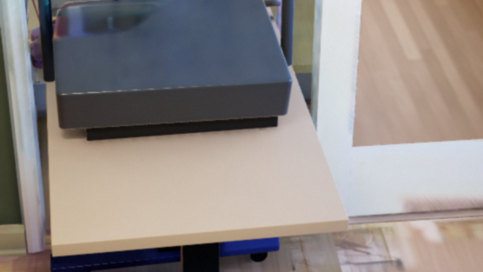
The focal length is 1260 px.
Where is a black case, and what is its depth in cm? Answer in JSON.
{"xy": [182, 65], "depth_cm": 282.2}
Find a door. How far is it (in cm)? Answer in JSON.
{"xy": [317, 6], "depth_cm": 364.5}
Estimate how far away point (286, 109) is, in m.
2.866
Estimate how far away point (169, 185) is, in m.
2.712
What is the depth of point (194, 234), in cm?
257.3
